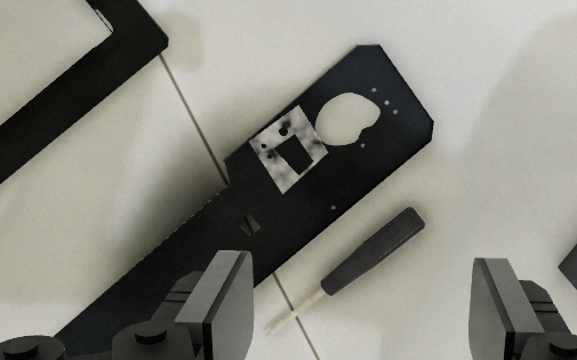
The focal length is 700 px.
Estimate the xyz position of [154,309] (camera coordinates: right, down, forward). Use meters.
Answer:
(-0.090, 0.089, 0.484)

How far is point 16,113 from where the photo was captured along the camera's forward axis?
0.446 metres

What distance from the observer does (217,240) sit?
469mm

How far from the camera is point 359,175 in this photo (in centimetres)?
45.4

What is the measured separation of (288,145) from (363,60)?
0.237 feet

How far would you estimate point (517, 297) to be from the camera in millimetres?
126

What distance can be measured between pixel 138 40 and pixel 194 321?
13.26 inches

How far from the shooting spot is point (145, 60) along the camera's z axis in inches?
17.12

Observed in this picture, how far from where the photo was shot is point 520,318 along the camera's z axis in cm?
11.8

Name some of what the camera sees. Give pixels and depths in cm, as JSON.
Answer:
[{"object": "long black panel", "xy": [288, 174], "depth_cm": 45.3}, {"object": "black handled screwdriver", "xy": [349, 274], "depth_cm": 45.8}]

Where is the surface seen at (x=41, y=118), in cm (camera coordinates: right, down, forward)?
(-15.0, -3.7, 44.7)

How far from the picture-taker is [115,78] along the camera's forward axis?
43.8 cm

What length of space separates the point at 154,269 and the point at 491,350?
37.3 cm

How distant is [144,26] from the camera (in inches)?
16.90
